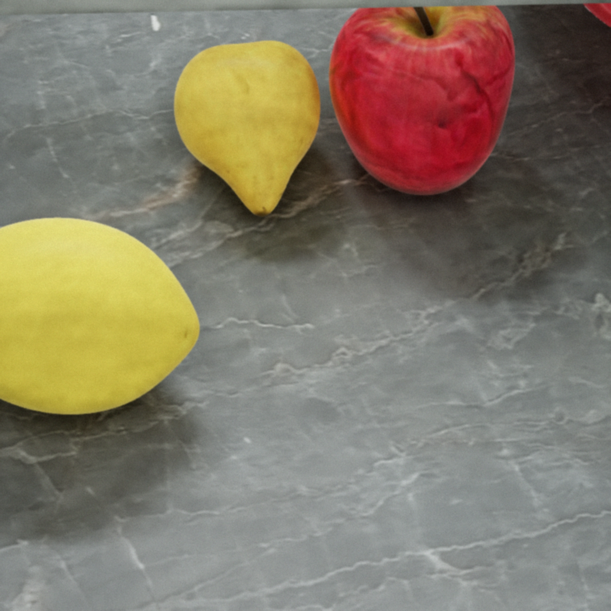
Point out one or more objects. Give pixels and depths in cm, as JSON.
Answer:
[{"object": "yellow pear", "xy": [243, 110], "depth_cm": 90.8}, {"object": "red apple", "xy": [440, 98], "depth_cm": 90.3}, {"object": "yellow lemon", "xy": [99, 340], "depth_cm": 82.4}]

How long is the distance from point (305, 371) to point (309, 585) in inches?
3.64

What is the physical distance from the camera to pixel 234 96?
2.978 ft

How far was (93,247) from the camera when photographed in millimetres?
829

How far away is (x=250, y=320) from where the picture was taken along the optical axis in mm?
900

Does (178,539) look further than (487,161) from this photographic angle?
No

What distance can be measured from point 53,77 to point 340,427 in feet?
0.657

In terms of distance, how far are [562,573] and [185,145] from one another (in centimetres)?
22.1

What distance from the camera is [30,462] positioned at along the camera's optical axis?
2.782ft

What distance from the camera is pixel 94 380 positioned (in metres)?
0.829

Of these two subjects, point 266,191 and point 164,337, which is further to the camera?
point 266,191

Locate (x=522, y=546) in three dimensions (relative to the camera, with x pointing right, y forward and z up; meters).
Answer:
(0.074, 0.844, -0.082)

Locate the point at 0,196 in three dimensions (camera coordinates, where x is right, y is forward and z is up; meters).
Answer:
(-0.114, 0.928, 0.041)

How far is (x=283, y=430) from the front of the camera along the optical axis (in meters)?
0.868

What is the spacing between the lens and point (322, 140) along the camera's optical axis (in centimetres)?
96.4

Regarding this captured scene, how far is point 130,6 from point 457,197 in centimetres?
54.0

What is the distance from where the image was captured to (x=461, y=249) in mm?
933

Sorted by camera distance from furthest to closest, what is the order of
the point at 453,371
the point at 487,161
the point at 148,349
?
the point at 487,161
the point at 453,371
the point at 148,349
